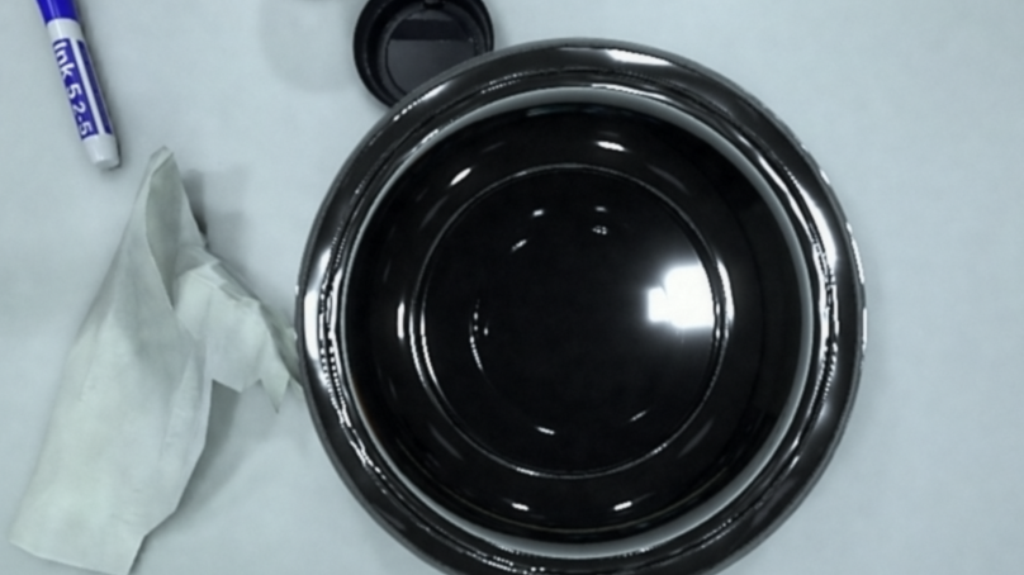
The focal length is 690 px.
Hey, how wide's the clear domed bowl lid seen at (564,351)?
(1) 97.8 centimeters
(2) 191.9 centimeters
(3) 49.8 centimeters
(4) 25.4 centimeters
(4)
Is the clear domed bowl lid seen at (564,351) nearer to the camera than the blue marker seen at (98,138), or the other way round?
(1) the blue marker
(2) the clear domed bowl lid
(2)
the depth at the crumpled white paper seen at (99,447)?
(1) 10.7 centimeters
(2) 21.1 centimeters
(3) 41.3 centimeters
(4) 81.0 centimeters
(3)
